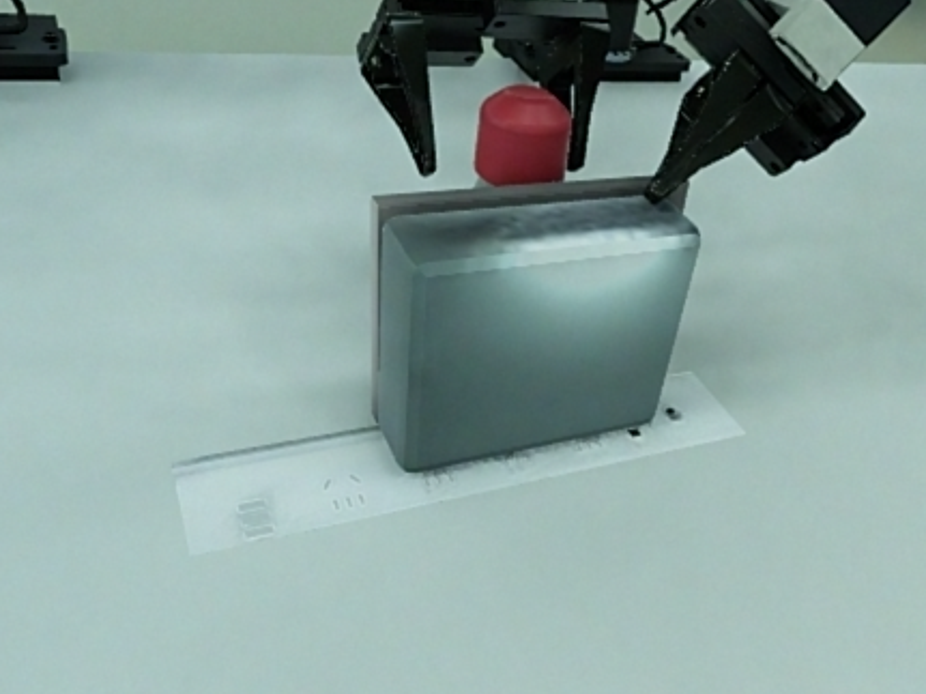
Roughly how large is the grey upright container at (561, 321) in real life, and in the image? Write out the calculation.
Real size ~ 15.7 cm
Opposite edges: (380, 346), (680, 321)
Apparent size = sqrt((680 - 380)**2 + (346 - 321)**2) = 301 px
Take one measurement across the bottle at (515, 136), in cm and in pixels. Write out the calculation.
Real size ~ 4.7 cm
Opposite edges: (476, 136), (569, 136)
Apparent size = 569 - 476 = 93 px
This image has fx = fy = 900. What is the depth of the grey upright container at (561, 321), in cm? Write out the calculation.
Depth = focal length * real size / apparent size = 900 * 15.7 / 301 = 46.9 cm
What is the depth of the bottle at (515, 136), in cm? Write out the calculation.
Depth = focal length * real size / apparent size = 900 * 4.7 / 93 = 45.5 cm
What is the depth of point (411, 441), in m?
0.451
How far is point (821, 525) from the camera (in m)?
0.489
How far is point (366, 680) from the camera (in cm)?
37.3
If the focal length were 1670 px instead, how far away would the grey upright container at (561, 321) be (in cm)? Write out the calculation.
Depth = focal length * real size / apparent size = 1670 * 15.7 / 301 = 87.1 cm
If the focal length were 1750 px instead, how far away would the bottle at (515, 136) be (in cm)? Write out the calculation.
Depth = focal length * real size / apparent size = 1750 * 4.7 / 93 = 88.4 cm
